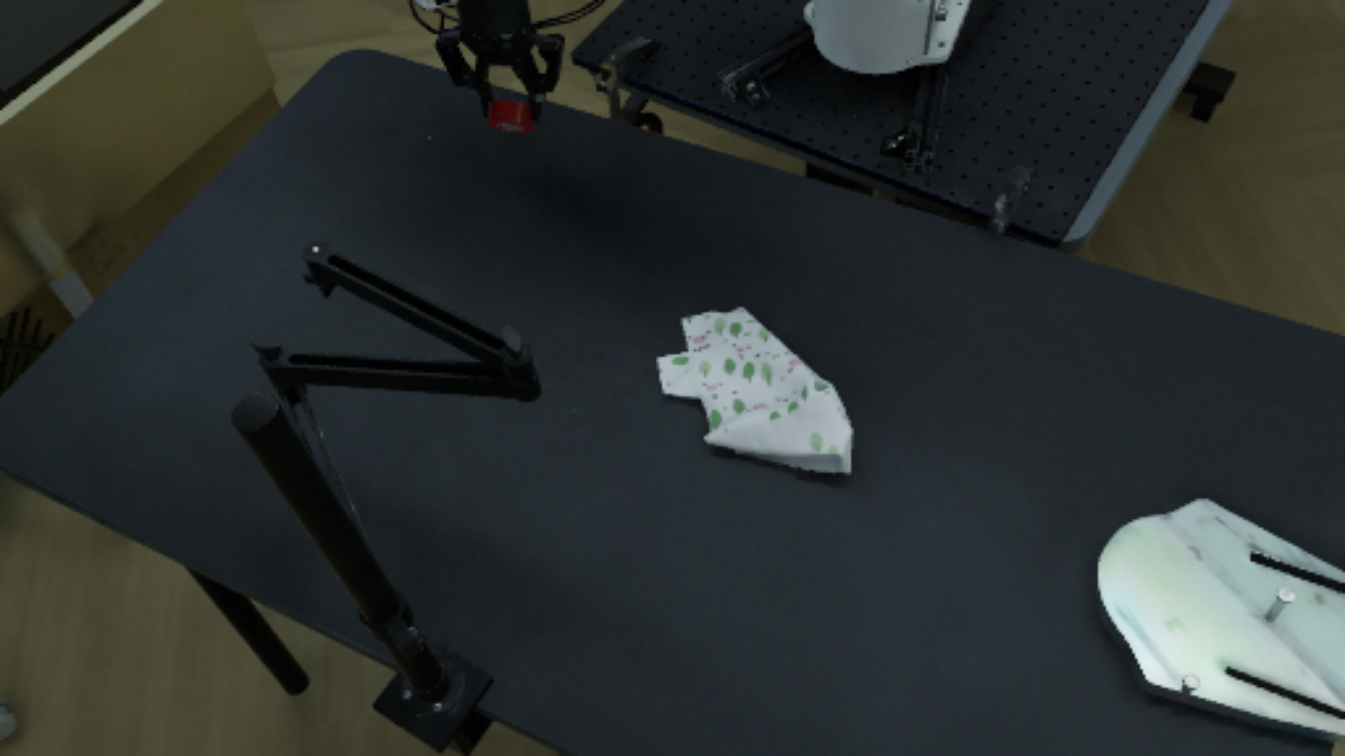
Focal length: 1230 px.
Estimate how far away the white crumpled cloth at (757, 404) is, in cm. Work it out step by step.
Physical span ≈ 11.5 cm
Edge pixels: (723, 446), (798, 358)
Span in pixels = √((798 - 723)² + (446 - 358)²) = 116 px
Depth = focal length · physical span / span in pixels = 1230 · 11.5 / 116 = 121.9 cm
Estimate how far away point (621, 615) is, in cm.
109.8
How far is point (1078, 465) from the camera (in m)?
1.15
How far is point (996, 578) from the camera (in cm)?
108.9
